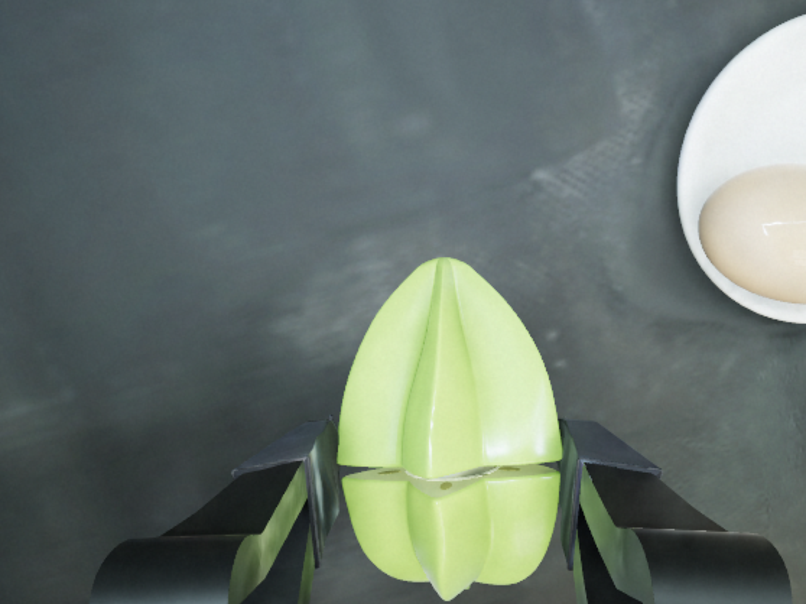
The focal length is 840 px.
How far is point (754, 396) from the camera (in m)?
0.310
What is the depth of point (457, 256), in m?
0.289
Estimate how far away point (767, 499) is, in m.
0.324
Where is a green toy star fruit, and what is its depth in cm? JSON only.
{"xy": [413, 389], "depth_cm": 18.2}
